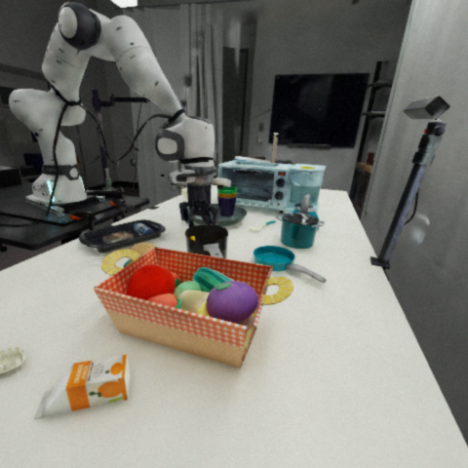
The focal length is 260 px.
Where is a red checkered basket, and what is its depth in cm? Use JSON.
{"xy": [128, 310], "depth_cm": 40.3}
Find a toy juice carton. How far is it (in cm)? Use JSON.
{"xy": [88, 393], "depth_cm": 31.9}
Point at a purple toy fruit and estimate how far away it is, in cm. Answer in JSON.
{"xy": [228, 305], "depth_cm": 36.3}
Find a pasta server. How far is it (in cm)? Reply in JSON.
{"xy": [17, 360], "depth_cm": 36.6}
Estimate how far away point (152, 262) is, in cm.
54.5
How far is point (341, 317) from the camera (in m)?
0.51
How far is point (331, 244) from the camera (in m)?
0.85
